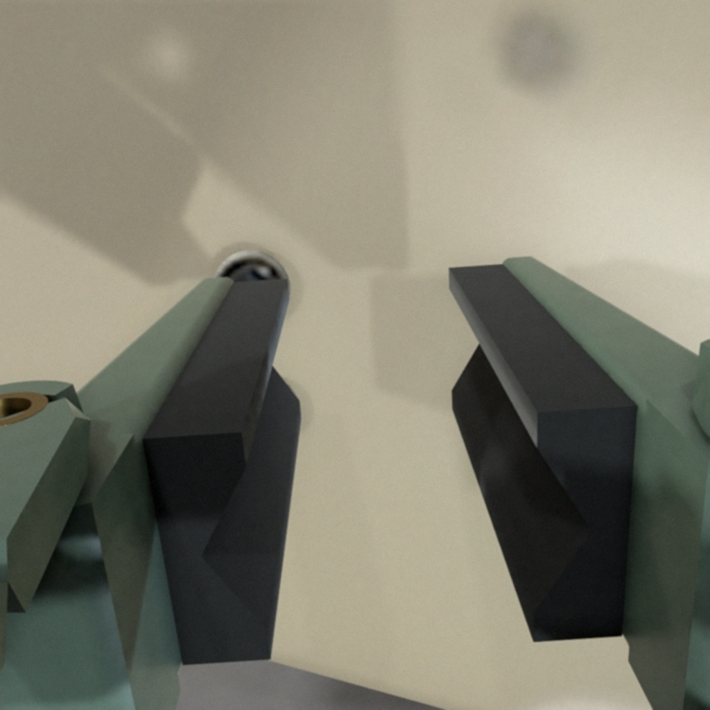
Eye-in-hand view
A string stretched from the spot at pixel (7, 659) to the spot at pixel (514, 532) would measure 1.7 inches.
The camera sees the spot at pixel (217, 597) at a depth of 2.4 inches.
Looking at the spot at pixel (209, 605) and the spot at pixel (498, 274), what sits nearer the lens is the spot at pixel (209, 605).
